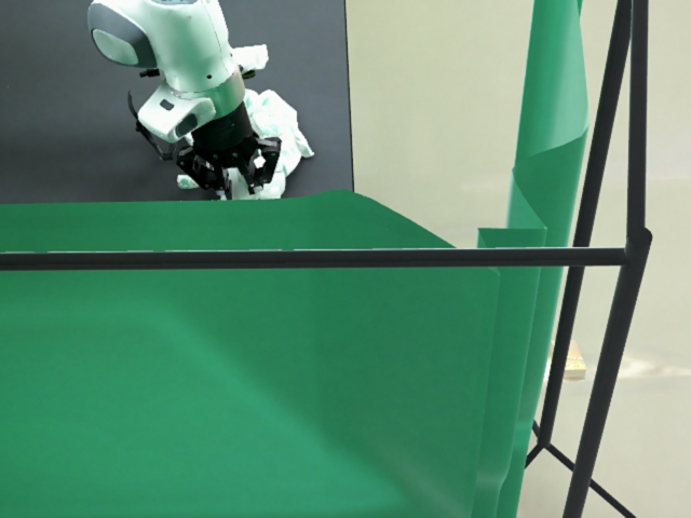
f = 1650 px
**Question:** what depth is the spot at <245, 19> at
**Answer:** 2.32 m

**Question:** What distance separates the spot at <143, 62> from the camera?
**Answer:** 1.93 m

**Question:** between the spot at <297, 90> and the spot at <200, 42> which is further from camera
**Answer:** the spot at <297, 90>

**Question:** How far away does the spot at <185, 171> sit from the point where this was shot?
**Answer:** 2.08 m

